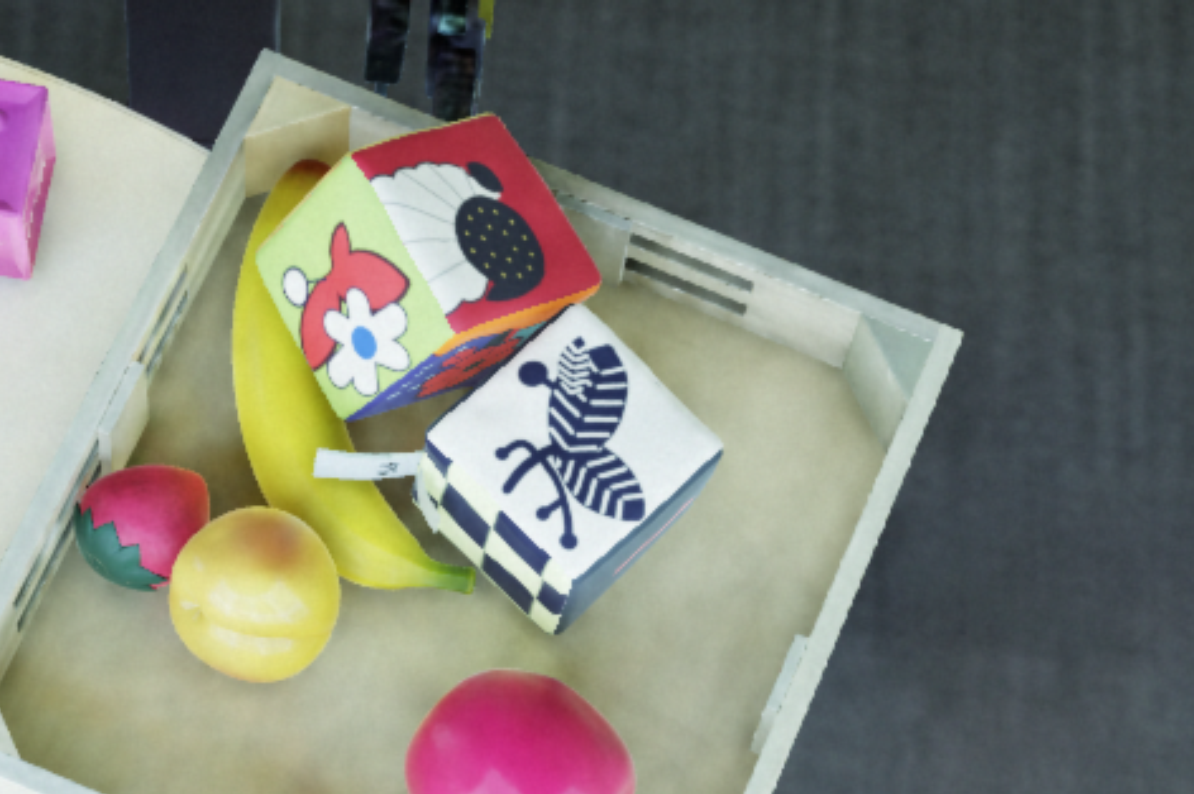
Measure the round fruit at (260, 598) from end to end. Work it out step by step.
Actual size ~ 6.1 cm
Edges: (195, 533), (315, 654)
Size in the image = sqrt((315 - 195)**2 + (654 - 533)**2) = 170 px
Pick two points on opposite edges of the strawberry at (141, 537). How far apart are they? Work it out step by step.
Actual size ~ 4.5 cm
Edges: (141, 465), (141, 591)
Size in the image = 591 - 465 = 126 px
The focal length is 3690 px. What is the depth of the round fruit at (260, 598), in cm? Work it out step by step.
Distance = focal length * actual size / size in the image = 3690 * 6.1 / 170 = 132.4 cm
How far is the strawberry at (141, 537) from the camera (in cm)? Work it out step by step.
Distance = focal length * actual size / size in the image = 3690 * 4.5 / 126 = 131.8 cm
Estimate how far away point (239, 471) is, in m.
1.37
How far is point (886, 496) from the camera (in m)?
1.34
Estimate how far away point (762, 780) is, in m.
1.30
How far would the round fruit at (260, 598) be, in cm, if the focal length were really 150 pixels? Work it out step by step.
Distance = focal length * actual size / size in the image = 150 * 6.1 / 170 = 5.4 cm
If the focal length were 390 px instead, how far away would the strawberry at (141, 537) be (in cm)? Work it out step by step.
Distance = focal length * actual size / size in the image = 390 * 4.5 / 126 = 13.9 cm
